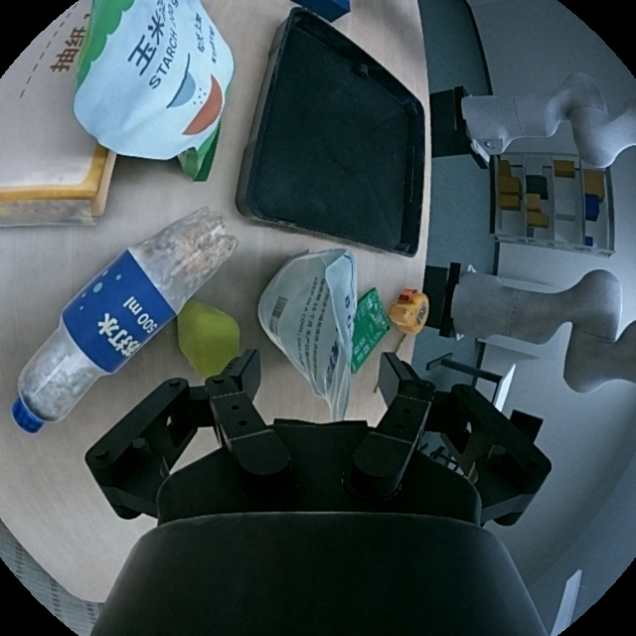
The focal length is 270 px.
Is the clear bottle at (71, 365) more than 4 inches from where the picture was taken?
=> Yep
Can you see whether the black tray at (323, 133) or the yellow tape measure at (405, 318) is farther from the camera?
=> yellow tape measure
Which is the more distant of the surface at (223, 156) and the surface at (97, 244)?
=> surface at (223, 156)
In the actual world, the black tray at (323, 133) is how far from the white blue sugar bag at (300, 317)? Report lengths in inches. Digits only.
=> 8.8
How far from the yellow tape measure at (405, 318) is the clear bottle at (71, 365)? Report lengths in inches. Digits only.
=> 15.8
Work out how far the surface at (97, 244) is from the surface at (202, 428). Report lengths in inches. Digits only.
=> 8.0
